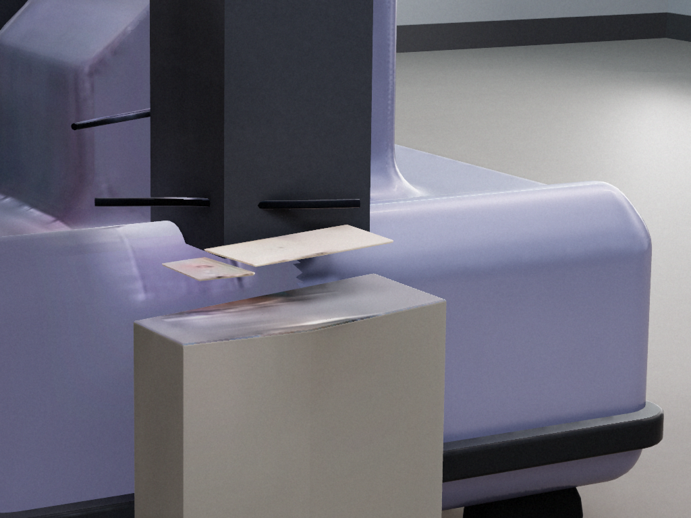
From where the picture was taken, the spot at [258, 300] is about 1.87m away.
In camera coordinates, the spot at [490, 427] has a depth of 2.11m.
The distance from the camera to the spot at [380, 383] is 1.84m.
